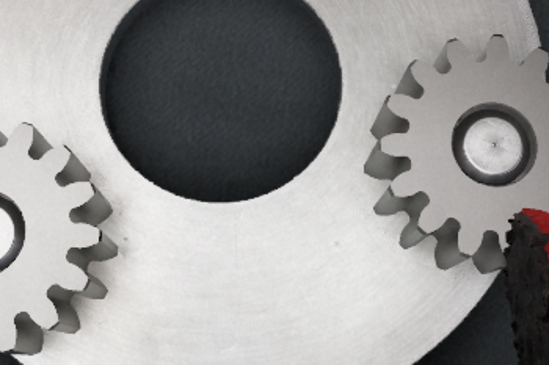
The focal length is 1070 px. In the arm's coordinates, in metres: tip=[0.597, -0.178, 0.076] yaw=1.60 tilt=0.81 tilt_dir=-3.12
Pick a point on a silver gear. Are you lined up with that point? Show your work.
Silver gear: at (463, 210)
Where the gripper would land if lowered vertically: (232, 310)
Gap right in the picture ≈ 0.042 m
Gap up in the picture ≈ 0.016 m
Picture right, in the arm's axes = (cos(yaw), sin(yaw)) = (cos(1.60), sin(1.60)) = (-0.029, 1.000)
Picture up, in the arm's axes = (-sin(yaw), cos(yaw)) = (-1.000, -0.029)
Move = gap right × picture right + gap up × picture up = 0.042 × (-0.029, 1.000) + 0.016 × (-1.000, -0.029) = (-0.017, 0.042) m
Goal = tip + move = (0.597, -0.178) + (-0.017, 0.042) = (0.580, -0.136) m
Length of the move = √((-0.017)² + 0.042²) = 0.045 m
Lined up (within 0.02 m)? 0.045 ≥ 0.02, so no
